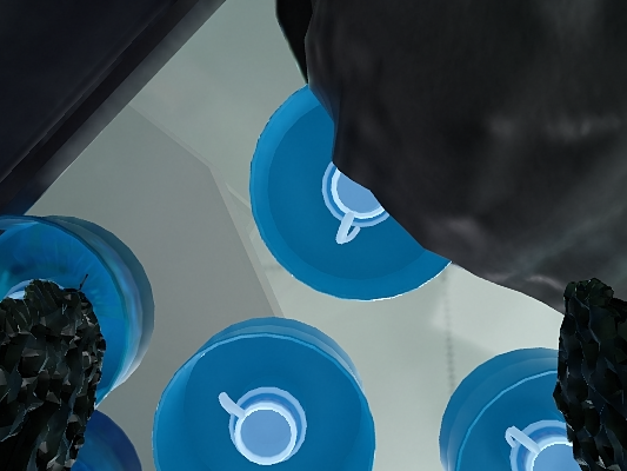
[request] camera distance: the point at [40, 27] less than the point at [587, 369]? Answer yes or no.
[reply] No
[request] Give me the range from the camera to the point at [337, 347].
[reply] 0.151 m
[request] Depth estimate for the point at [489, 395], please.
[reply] 0.135 m
